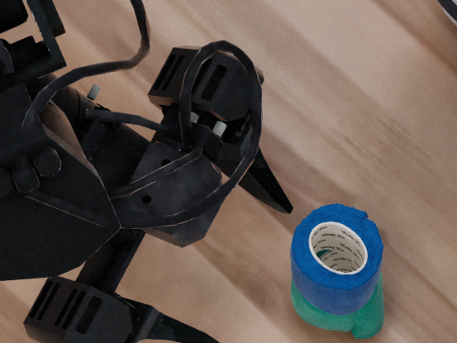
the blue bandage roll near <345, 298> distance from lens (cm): 96.6
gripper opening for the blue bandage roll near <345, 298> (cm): 4.7
